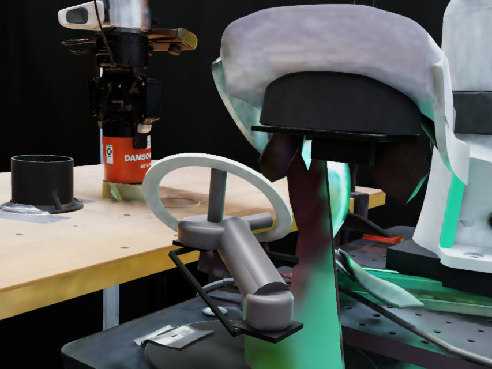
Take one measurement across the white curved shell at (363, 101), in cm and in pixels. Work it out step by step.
Actual size ≈ 17.8 cm
Endpoints: (212, 76), (455, 117)
Size in pixels = √((455 - 212)² + (117 - 76)²) = 246 px
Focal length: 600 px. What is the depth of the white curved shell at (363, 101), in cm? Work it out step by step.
Depth = focal length × actual size / size in pixels = 600 × 17.8 / 246 = 43.4 cm
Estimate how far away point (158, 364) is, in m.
0.39
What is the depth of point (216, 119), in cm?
144.5
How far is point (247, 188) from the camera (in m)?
1.10
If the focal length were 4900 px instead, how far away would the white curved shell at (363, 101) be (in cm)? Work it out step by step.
Depth = focal length × actual size / size in pixels = 4900 × 17.8 / 246 = 354.6 cm
